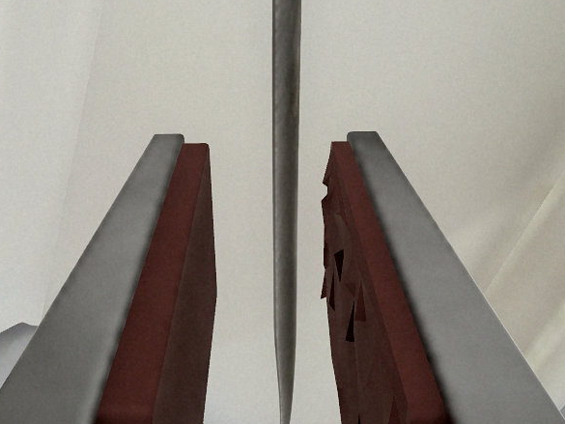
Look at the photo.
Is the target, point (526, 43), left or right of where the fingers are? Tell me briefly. Right for point (526, 43).
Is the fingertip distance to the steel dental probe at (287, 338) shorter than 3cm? Nope
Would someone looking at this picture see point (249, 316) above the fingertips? Nope.
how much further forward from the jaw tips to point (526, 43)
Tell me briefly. Around 1.9cm forward.
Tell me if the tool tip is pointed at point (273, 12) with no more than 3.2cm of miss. Yep
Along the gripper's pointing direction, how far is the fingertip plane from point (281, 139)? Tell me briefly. Around 2.2cm to go.
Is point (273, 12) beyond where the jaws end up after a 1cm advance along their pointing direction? Yep
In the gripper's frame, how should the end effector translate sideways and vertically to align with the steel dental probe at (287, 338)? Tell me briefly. It's 0.4cm right and 3.5cm down.
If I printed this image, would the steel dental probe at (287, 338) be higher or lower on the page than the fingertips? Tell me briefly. In the image, the steel dental probe at (287, 338) appears lower than the fingertips.
